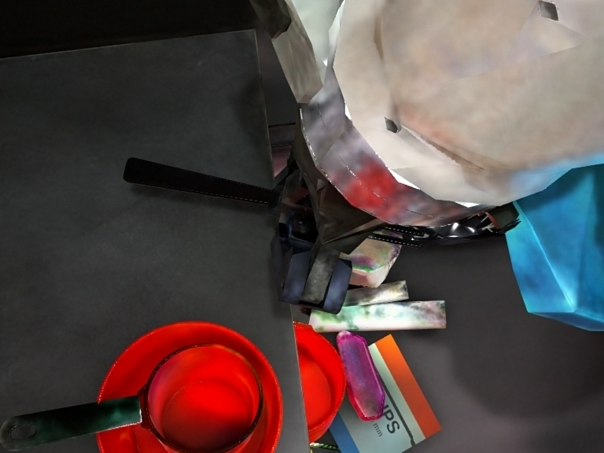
What's the depth to the fork at [189, 179] in m?
around 0.532 meters
Where along the depth axis is the spot at [503, 103], counting from the camera in m?
around 0.233 meters
Distance of the spot at [427, 274] from the lens in m?
around 0.704 meters
